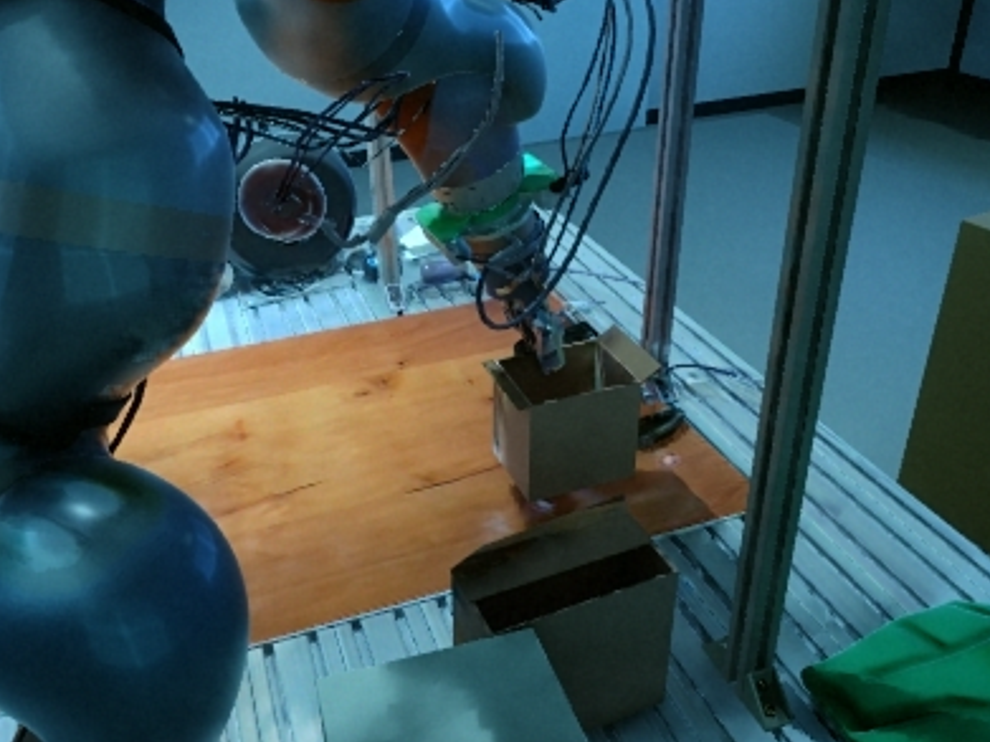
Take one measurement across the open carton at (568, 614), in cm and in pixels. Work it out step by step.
Physical size: about 18.2 cm
Endpoints: (536, 527), (608, 723)
Size in the image = sqrt((608 - 536)^2 + (723 - 527)^2) = 209 px
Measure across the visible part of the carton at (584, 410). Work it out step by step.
Physical size: about 17.2 cm
Endpoints: (494, 434), (640, 396)
Size in the image = sqrt((640 - 494)^2 + (434 - 396)^2) = 151 px
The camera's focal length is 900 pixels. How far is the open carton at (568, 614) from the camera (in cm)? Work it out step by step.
Distance from the camera = focal length * physical size / size in the image = 900 * 18.2 / 209 = 78.4 cm
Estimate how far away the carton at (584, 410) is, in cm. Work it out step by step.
Distance from the camera = focal length * physical size / size in the image = 900 * 17.2 / 151 = 102.5 cm
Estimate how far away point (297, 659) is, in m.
0.869
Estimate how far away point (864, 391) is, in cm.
253.7
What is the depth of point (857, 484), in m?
1.057
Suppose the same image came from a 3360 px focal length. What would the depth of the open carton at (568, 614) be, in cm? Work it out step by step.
Distance from the camera = focal length * physical size / size in the image = 3360 * 18.2 / 209 = 292.6 cm
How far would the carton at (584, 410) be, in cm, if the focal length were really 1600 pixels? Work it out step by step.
Distance from the camera = focal length * physical size / size in the image = 1600 * 17.2 / 151 = 182.3 cm
